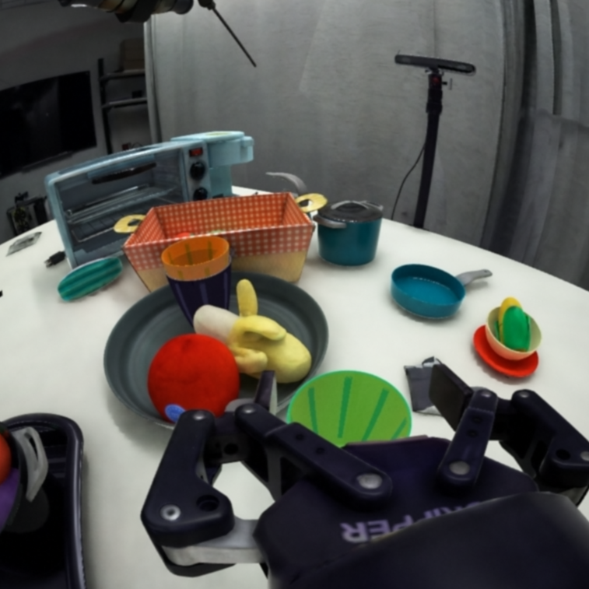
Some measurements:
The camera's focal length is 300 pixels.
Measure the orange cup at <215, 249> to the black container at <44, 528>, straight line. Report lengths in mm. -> 337 mm
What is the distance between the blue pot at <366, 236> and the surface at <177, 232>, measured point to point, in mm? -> Roughly 337 mm.
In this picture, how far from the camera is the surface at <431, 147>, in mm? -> I'd say 560 mm.
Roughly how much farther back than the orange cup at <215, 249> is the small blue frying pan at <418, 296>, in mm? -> 63 mm, approximately.
